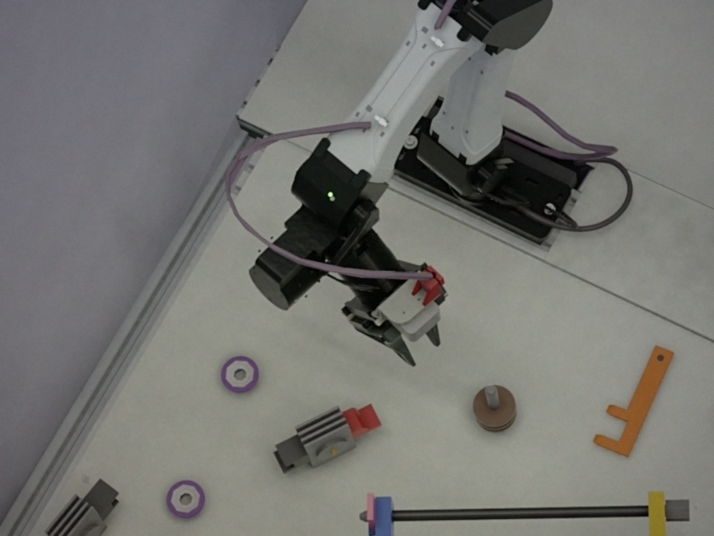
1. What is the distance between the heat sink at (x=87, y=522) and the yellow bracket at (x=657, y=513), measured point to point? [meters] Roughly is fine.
0.6 m
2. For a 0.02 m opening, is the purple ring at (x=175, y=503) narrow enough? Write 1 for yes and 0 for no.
0
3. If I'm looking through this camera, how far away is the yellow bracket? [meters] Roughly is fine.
2.8 m
